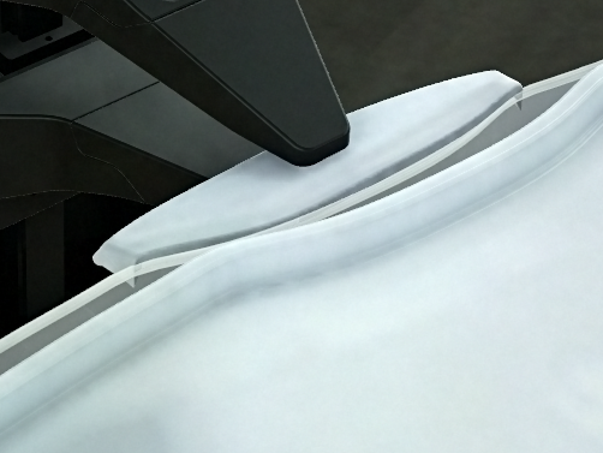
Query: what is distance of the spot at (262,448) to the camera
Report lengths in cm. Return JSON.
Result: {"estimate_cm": 38.8}
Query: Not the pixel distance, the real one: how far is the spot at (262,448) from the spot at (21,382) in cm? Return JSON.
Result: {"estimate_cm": 3.4}
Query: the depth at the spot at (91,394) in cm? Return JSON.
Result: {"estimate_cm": 39.7}
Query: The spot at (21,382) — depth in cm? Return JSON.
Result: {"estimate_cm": 39.0}
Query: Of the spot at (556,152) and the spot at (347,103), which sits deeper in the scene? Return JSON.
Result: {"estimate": "spot at (347,103)"}
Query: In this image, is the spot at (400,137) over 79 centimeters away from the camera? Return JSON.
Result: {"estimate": false}
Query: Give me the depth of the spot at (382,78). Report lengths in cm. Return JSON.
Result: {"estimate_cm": 238.7}
